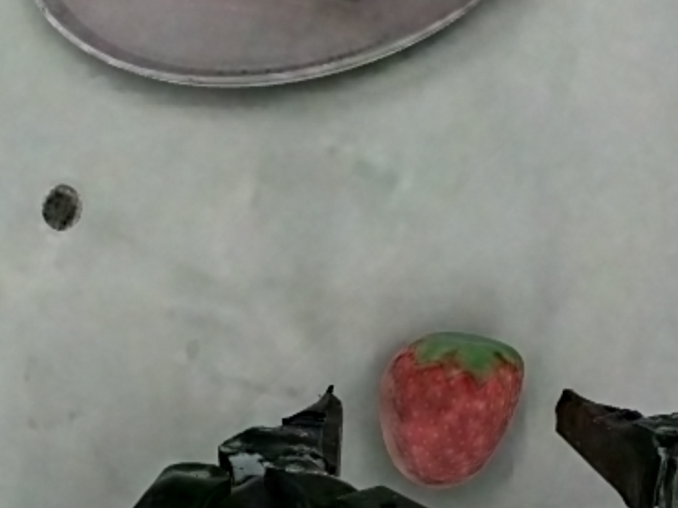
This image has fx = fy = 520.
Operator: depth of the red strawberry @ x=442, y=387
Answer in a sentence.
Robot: The distance between the camera and the red strawberry @ x=442, y=387 comes out to 15.7cm.
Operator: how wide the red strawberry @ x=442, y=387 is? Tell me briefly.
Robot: The red strawberry @ x=442, y=387 is approximately 4.6cm in width.
